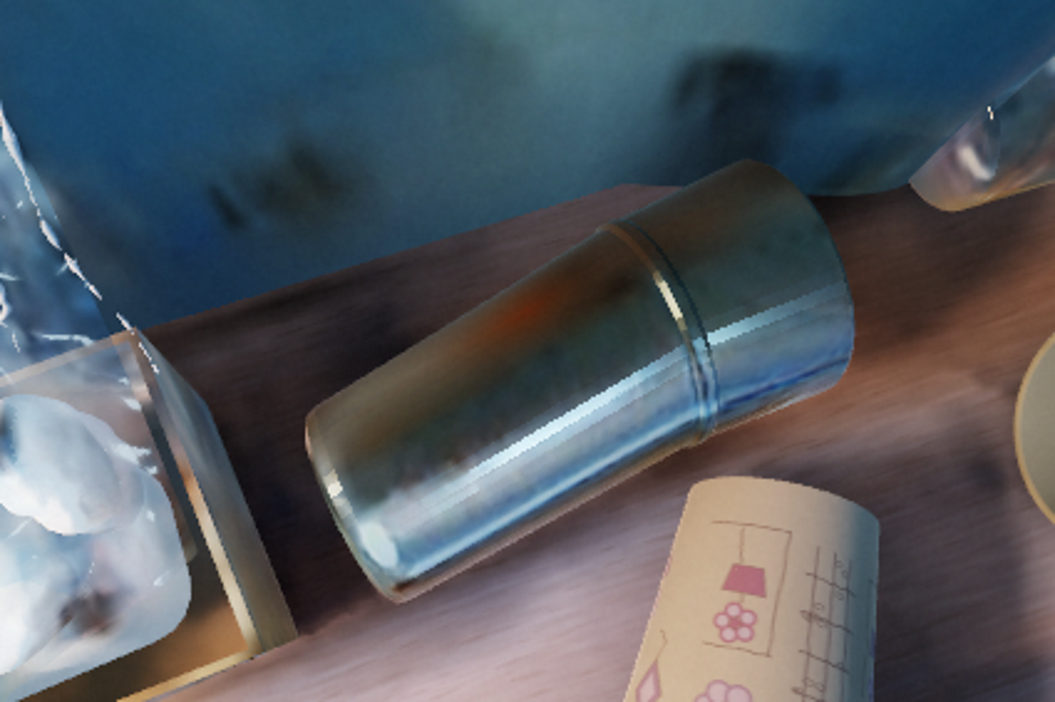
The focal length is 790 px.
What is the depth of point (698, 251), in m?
0.208
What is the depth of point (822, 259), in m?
0.207
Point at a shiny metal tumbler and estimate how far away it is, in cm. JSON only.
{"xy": [673, 306], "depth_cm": 20.6}
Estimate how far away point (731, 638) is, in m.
0.202
